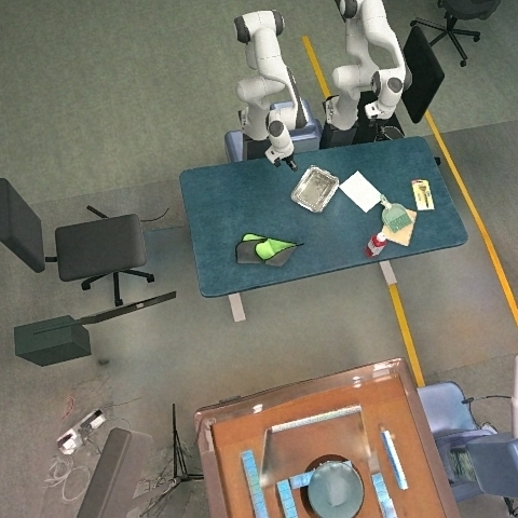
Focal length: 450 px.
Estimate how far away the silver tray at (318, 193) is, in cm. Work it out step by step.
Physical size: about 18.8 cm
Edge pixels: (301, 179), (331, 198)
Size in pixels = sqrt((331 - 301)^2 + (198 - 179)^2) = 36 px
Depth = focal length * physical size / size in pixels = 450 * 18.8 / 36 = 235.0 cm
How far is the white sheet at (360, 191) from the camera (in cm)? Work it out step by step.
Physical size: about 20.0 cm
Edge pixels: (348, 179), (374, 204)
Size in pixels = sqrt((374 - 348)^2 + (204 - 179)^2) = 36 px
Depth = focal length * physical size / size in pixels = 450 * 20.0 / 36 = 250.0 cm
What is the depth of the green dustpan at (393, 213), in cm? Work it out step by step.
Physical size: about 21.3 cm
Edge pixels: (379, 194), (403, 227)
Size in pixels = sqrt((403 - 379)^2 + (227 - 194)^2) = 41 px
Depth = focal length * physical size / size in pixels = 450 * 21.3 / 41 = 233.8 cm
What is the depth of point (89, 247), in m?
2.456
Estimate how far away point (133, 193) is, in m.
3.128
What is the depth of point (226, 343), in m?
2.791
